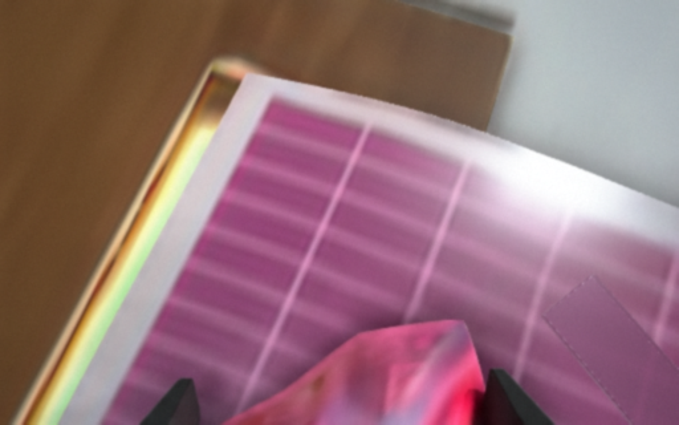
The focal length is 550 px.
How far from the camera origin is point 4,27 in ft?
0.597

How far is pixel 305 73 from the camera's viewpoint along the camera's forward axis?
17.6cm

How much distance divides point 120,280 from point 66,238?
0.068ft

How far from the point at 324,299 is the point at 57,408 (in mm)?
74

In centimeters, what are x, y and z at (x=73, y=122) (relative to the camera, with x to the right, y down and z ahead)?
(-8.2, -2.8, 17.0)

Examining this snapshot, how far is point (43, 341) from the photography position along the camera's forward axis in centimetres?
14.9

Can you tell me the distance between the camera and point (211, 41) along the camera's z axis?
18.0 cm

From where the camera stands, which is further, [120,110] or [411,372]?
[120,110]

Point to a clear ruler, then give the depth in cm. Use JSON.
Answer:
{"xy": [608, 322], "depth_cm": 14.5}

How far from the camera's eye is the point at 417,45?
0.589ft

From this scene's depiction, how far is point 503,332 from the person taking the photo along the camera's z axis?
0.147 metres

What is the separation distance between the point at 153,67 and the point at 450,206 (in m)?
0.103

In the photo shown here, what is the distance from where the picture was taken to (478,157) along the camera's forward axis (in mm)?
164

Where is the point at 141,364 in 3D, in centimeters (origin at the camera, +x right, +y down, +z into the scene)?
(-5.2, 4.0, 14.4)

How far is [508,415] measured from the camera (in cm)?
11.4

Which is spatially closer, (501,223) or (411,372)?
(411,372)

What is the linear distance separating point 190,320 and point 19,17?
120 millimetres
